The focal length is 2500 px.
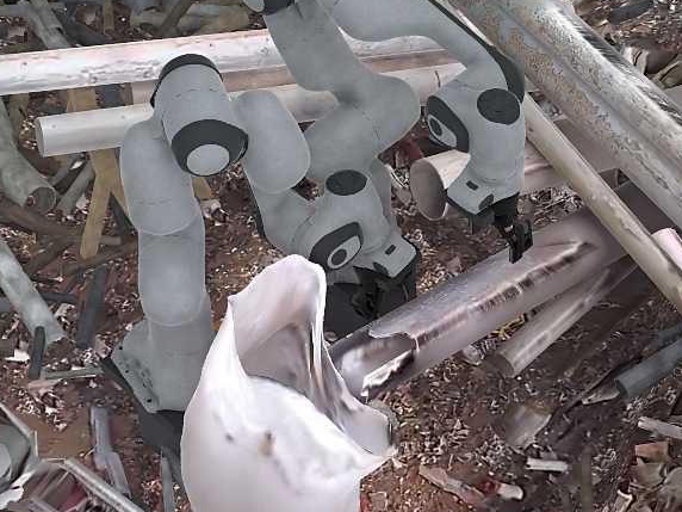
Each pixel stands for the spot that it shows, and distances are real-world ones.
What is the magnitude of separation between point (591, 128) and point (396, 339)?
1.617 ft

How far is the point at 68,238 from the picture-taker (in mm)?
4824

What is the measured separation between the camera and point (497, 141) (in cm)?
395.6

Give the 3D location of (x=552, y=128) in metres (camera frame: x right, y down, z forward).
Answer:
(0.362, -0.218, 4.271)

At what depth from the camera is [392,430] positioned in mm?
4073

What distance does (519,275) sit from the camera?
4.295m

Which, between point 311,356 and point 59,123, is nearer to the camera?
point 311,356

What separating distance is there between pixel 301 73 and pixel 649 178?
24.36 inches

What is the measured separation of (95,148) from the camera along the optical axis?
464.7cm

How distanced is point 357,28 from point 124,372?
79.4 centimetres

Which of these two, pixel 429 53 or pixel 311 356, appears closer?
pixel 311 356

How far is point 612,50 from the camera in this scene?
4220mm

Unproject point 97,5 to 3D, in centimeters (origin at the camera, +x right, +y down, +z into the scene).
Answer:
(-51.2, -52.5, 523.9)

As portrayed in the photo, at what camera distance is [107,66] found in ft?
15.385

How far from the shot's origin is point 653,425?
4.416 m

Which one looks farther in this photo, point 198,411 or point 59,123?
point 59,123

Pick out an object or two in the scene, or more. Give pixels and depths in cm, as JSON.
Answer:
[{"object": "white open sack", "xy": [260, 392], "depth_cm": 400.8}, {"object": "scrap pipe", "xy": [101, 492], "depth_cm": 436.5}, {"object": "long beige pipe", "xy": [640, 252], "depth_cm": 419.3}, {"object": "long pinkish-white pole", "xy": [18, 76], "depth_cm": 464.4}]

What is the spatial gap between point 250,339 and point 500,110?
585 mm
